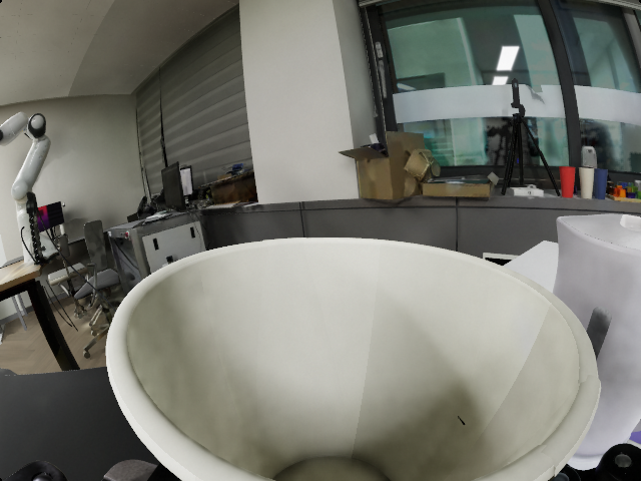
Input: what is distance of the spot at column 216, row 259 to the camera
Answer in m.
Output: roughly 0.071 meters
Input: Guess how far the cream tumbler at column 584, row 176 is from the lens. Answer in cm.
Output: roughly 84.1 centimeters
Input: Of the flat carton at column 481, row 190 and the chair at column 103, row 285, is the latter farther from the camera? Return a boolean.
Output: true
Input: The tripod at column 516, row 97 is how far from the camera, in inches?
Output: roughly 41.0 inches
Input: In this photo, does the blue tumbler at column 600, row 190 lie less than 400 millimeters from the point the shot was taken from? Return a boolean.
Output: false
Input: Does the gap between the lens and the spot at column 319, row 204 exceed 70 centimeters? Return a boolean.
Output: true
